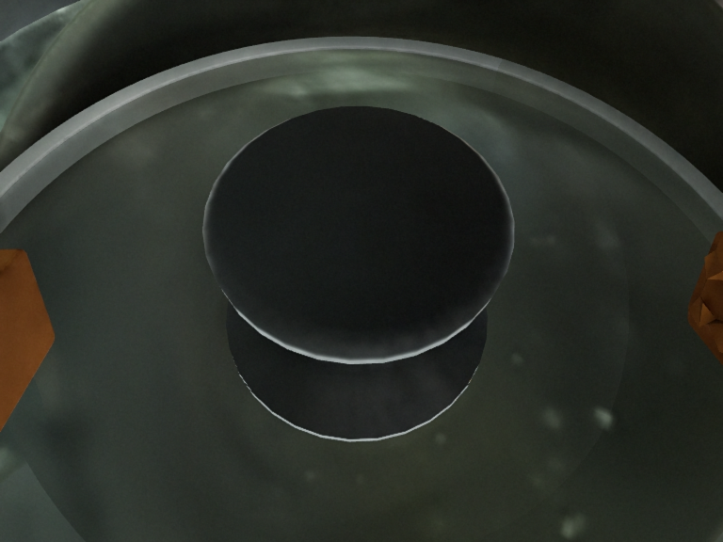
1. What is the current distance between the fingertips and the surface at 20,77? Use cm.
~16.5 cm.
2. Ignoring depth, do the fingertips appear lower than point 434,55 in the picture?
Yes.
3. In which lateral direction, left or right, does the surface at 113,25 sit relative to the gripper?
Left.
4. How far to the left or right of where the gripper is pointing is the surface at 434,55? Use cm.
Right 2.3 cm.
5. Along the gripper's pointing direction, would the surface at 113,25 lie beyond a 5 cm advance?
Yes.
